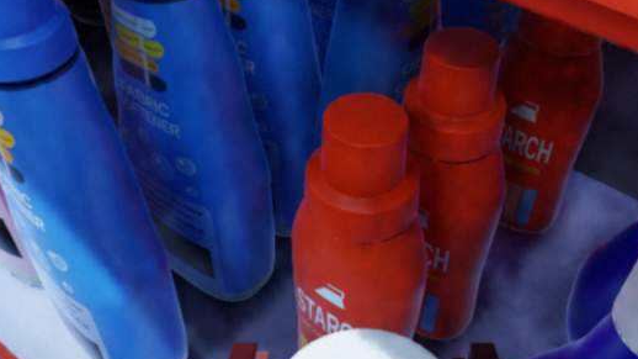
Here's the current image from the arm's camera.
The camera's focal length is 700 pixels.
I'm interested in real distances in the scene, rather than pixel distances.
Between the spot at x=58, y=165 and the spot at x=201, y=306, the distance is 0.157m.
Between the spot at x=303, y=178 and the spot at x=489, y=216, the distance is 0.114m.
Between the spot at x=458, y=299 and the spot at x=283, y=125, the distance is 0.120m.
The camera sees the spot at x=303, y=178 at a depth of 0.373m.
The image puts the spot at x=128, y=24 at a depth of 0.277m.
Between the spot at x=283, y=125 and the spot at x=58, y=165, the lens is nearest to the spot at x=58, y=165.
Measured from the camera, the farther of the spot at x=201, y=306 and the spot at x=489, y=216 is the spot at x=201, y=306.
